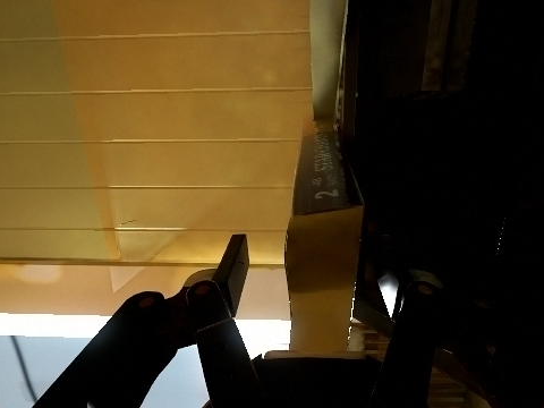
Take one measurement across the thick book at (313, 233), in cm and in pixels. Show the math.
Actual span ≈ 3.0 cm
Edge pixels: (286, 230), (361, 239)
Span in the image = √((361 - 286)² + (239 - 230)²) = 76 px
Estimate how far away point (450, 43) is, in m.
0.27
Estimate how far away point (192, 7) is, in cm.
41.3
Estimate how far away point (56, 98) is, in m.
0.46
